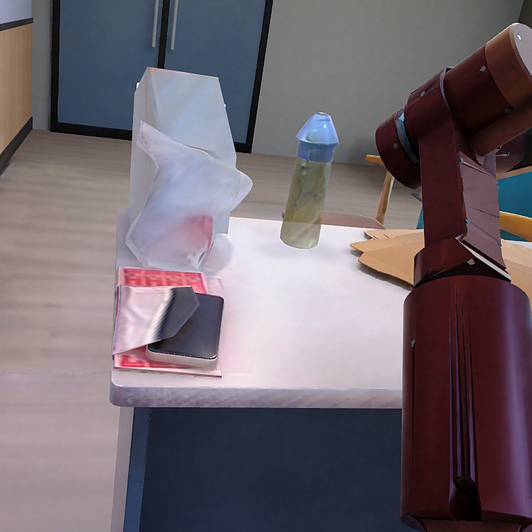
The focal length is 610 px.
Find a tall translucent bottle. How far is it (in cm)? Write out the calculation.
Location: (298, 213)
Endpoints: (297, 247), (312, 161)
Size in pixels = sqrt((312 - 297)**2 + (247 - 161)**2) = 87 px
True size ~ 14.8 cm
Distance = focal length * true size / size in pixels = 610 * 14.8 / 87 = 103.8 cm
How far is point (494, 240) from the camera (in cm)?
31.6
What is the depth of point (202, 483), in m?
1.304
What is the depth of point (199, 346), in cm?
65.1
